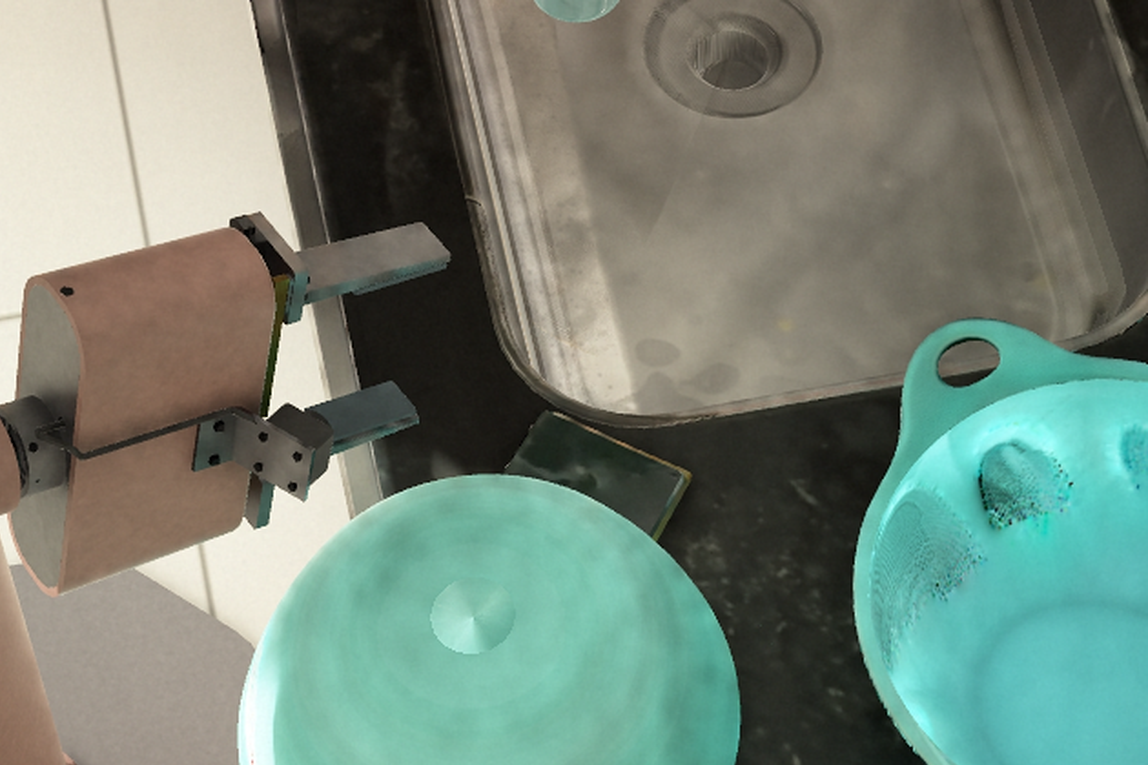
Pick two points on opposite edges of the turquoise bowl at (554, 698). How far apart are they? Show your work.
Real size ≈ 20.7 cm
Edge pixels: (247, 673), (735, 673)
Size in the image = 735 − 247 = 488 px
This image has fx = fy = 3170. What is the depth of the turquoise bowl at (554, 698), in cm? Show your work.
Depth = focal length × real size / size in the image = 3170 × 20.7 / 488 = 134.5 cm
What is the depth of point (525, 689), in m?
1.274
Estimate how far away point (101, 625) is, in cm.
240.6
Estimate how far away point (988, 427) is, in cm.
136.9
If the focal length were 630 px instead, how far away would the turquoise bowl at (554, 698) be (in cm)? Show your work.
Depth = focal length × real size / size in the image = 630 × 20.7 / 488 = 26.7 cm
